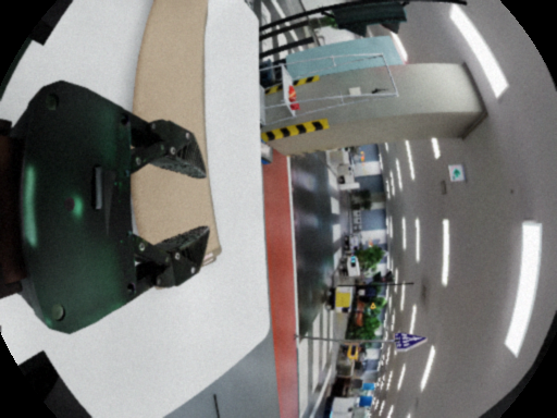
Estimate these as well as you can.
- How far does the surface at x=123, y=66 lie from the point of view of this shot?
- about 205 millimeters
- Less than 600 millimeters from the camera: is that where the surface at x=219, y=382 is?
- no
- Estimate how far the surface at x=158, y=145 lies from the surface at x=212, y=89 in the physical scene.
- about 386 millimeters
